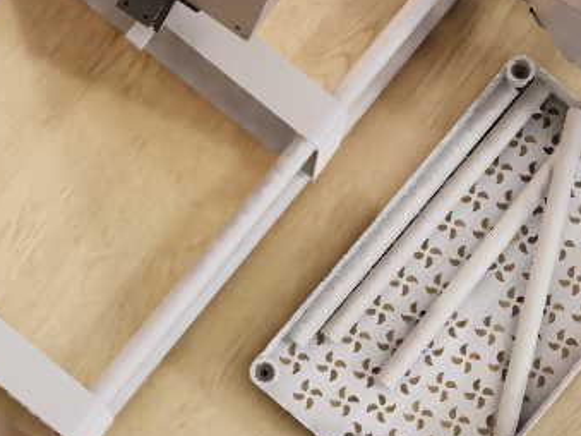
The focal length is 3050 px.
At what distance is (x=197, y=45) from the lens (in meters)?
2.21

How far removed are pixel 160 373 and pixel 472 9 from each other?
1.242 feet

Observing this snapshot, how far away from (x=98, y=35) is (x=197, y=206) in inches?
6.18

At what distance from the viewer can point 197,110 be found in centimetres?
240.5

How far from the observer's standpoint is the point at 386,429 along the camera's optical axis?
7.796 feet

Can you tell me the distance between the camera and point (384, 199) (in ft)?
7.87

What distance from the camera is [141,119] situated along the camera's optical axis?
94.65 inches

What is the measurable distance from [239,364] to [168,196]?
0.14 meters

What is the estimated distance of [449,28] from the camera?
2.41 meters

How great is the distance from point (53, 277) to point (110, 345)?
0.229ft

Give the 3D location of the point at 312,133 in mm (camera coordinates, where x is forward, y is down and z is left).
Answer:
(2206, -61, -16)

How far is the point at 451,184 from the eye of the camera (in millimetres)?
2380

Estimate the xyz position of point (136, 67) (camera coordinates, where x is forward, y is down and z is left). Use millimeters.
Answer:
(2408, -118, 121)

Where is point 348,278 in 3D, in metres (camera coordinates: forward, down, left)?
(2.372, 0.047, -0.045)

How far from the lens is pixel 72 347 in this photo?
238.6cm

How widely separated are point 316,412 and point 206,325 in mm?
110

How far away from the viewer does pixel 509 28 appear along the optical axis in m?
2.41
